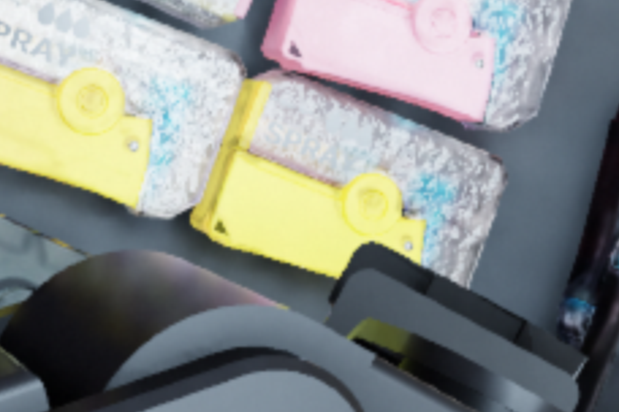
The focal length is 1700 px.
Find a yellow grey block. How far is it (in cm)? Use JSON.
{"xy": [85, 120], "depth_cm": 50.5}
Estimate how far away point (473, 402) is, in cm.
32.4
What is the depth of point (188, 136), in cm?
51.9
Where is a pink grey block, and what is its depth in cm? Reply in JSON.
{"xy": [332, 17], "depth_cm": 53.0}
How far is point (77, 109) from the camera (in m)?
0.504
